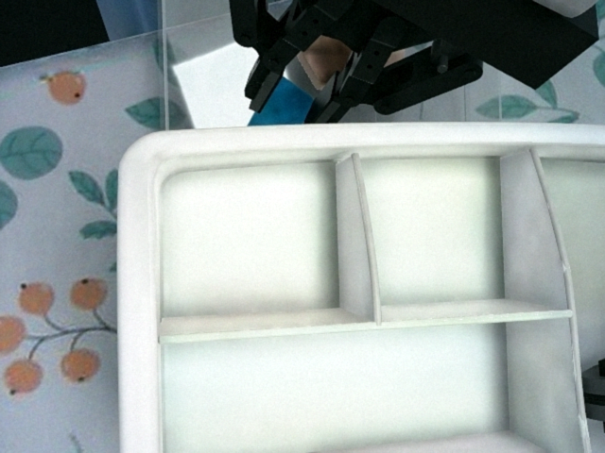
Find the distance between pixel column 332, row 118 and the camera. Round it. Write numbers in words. thirty-two centimetres
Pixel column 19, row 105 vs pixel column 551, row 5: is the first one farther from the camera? yes
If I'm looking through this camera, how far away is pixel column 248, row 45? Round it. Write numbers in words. twenty-eight centimetres
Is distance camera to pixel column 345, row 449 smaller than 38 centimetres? yes
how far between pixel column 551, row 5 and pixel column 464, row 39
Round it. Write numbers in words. three centimetres
